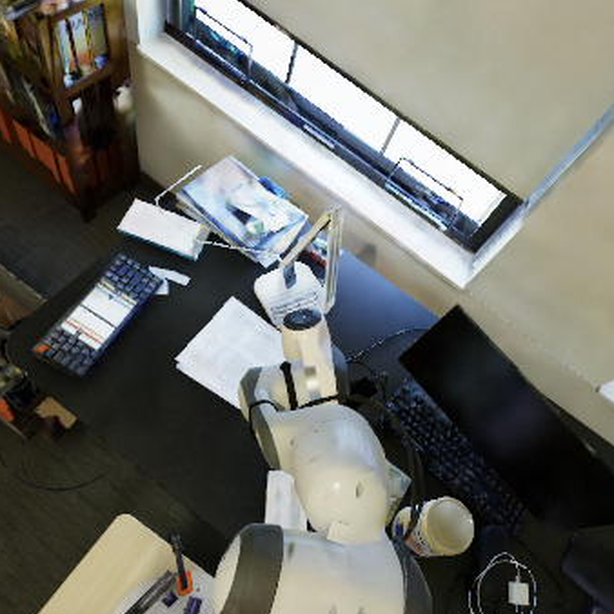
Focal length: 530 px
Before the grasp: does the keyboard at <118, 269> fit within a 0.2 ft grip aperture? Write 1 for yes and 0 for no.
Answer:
0
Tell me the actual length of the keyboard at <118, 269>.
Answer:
~1.0 ft
